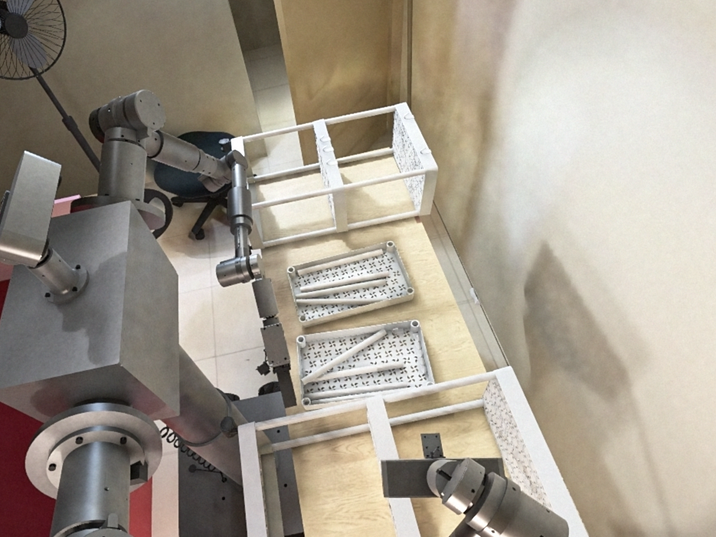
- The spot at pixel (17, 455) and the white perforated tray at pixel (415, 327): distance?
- That's roughly 148.1 centimetres.
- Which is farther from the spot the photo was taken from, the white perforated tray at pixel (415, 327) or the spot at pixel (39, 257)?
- The white perforated tray at pixel (415, 327) is more distant.
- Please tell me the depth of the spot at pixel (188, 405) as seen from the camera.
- 91.9 centimetres or so.
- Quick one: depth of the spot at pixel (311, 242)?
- About 146.0 centimetres.
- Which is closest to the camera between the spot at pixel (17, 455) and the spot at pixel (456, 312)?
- The spot at pixel (456, 312).
